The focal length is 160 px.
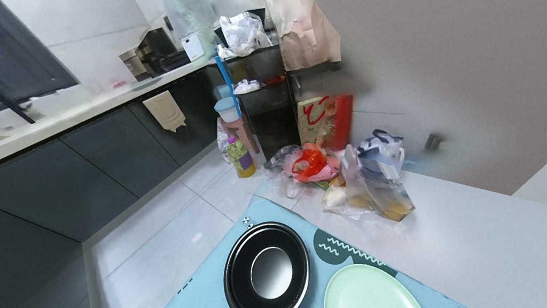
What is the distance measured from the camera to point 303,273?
280 millimetres

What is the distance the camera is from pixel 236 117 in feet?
3.87

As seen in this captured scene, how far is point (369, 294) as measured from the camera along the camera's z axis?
0.26 meters

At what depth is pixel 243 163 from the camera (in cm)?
112.8

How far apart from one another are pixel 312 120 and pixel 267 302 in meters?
0.91

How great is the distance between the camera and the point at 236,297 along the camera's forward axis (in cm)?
28.0

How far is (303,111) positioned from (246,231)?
29.98 inches

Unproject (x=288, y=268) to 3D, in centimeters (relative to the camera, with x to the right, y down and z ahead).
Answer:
(3.0, 22.3, 32.1)

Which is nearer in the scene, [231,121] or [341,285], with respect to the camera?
[341,285]

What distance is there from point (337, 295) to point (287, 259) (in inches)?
4.02

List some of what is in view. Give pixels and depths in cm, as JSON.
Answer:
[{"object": "white bucket", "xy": [226, 117], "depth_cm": 116.3}, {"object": "black bowl", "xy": [272, 256], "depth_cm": 34.3}]

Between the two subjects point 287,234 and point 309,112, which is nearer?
point 287,234

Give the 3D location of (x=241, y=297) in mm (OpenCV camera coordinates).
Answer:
(-55, 249, 285)

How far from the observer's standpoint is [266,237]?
359mm

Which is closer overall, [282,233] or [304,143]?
[282,233]

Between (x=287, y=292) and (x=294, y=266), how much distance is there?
43 mm

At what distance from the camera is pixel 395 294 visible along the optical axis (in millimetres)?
257

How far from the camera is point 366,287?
0.27 metres
